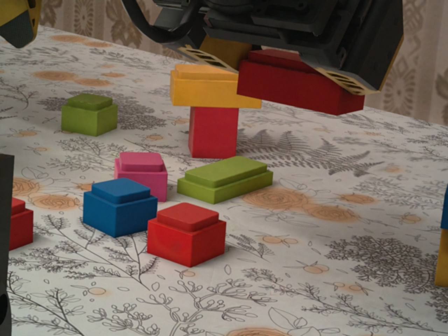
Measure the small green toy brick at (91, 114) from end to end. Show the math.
Actual size ≈ 4.4 cm
Edges: (61, 109), (117, 119)
Size in the image = √((117 - 61)² + (119 - 109)²) = 57 px
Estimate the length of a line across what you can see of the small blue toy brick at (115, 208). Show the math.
Actual size ≈ 4.4 cm
Edges: (83, 208), (157, 208)
Size in the image = 157 - 83 = 74 px
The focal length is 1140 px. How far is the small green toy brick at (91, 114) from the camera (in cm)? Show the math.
Depth = focal length · actual size / size in the image = 1140 · 4.4 / 57 = 88.0 cm
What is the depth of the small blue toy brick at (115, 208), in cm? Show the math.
Depth = focal length · actual size / size in the image = 1140 · 4.4 / 74 = 67.8 cm
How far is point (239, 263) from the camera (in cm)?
63.1
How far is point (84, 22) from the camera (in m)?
1.299
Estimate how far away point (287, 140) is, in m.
0.885
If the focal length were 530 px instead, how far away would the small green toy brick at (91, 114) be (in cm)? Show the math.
Depth = focal length · actual size / size in the image = 530 · 4.4 / 57 = 40.9 cm
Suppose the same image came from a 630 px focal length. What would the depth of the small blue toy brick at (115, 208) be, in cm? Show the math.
Depth = focal length · actual size / size in the image = 630 · 4.4 / 74 = 37.5 cm
